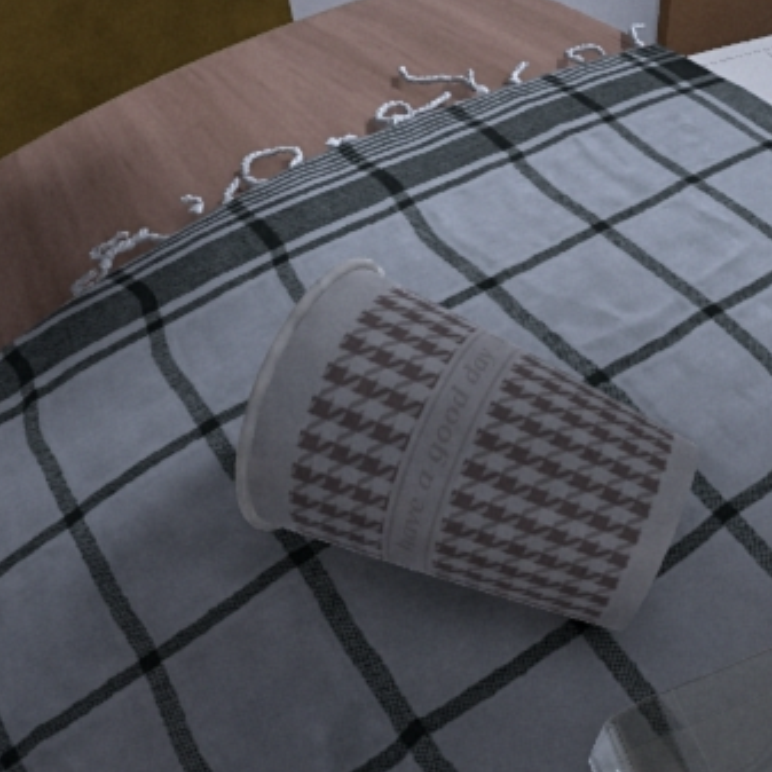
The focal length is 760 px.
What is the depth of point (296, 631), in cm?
19.9
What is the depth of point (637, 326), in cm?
25.4
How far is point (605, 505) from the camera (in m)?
0.158
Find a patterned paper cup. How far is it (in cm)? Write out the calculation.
Pixel: (356, 424)
Edge pixels: (261, 367), (659, 566)
Apparent span = √((659 - 261)² + (566 - 367)²) = 445 px
Physical span ≈ 9.6 cm
Depth = focal length · physical span / apparent span = 760 · 9.6 / 445 = 16.4 cm
